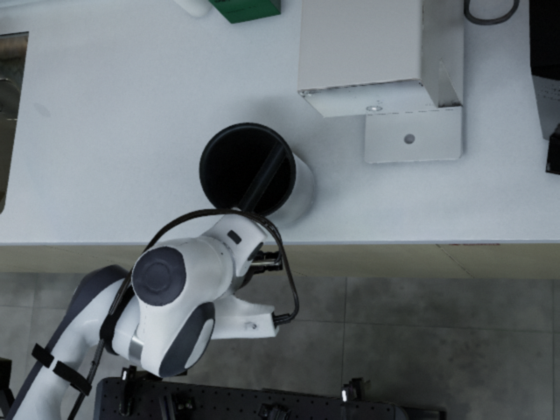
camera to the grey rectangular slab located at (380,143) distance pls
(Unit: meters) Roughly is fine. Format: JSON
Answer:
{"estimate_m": 1.3}
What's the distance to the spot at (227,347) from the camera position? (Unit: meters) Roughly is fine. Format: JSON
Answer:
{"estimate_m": 2.3}
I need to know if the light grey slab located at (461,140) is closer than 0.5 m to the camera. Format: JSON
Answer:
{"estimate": false}
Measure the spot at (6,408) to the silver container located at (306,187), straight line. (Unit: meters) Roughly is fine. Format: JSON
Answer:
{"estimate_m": 0.7}
